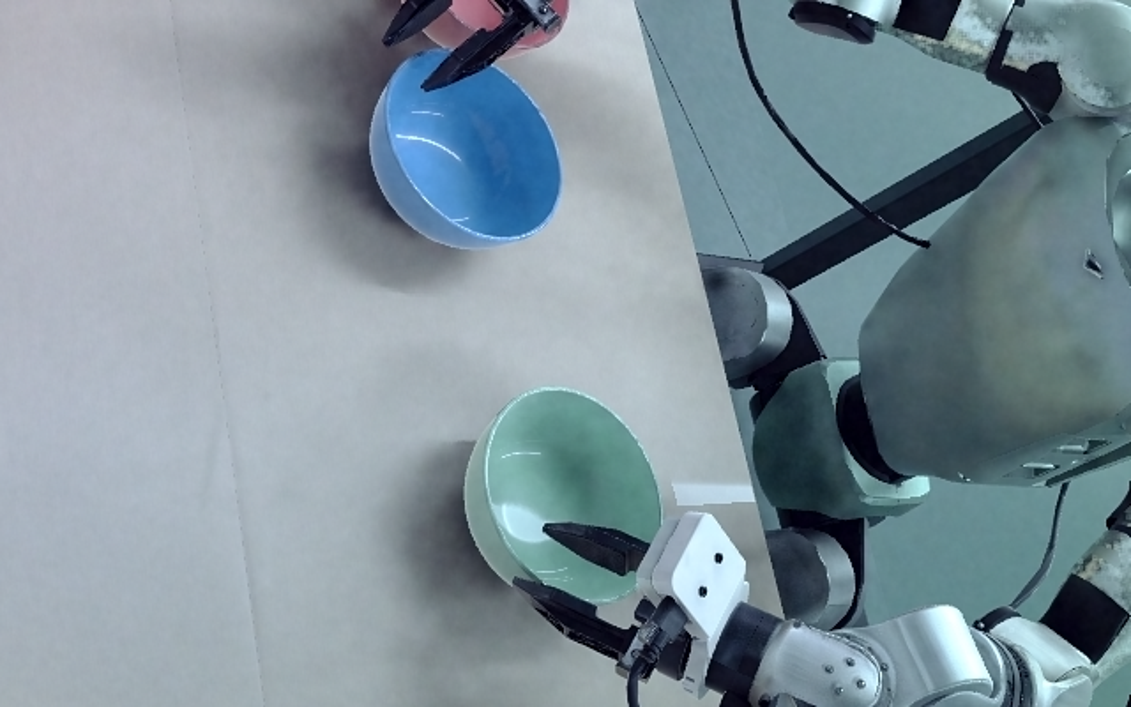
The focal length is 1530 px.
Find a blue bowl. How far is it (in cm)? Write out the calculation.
Position in the image: (506, 177)
Edges: (388, 79), (540, 231)
Span in pixels = sqrt((540 - 388)**2 + (231 - 79)**2) = 215 px
True span ~ 13.1 cm
Depth = focal length * true span / span in pixels = 1530 * 13.1 / 215 = 93.2 cm
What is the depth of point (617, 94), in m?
1.139
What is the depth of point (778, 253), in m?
2.190
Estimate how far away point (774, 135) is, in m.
2.578
